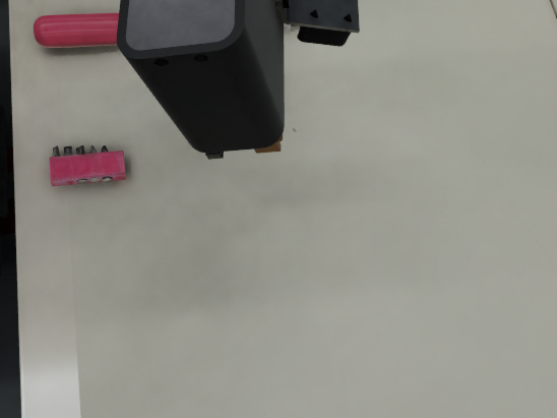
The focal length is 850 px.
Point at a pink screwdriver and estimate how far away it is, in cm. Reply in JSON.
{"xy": [72, 26], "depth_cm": 55.5}
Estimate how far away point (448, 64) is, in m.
0.598
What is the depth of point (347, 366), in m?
0.492
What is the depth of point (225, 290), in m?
0.506
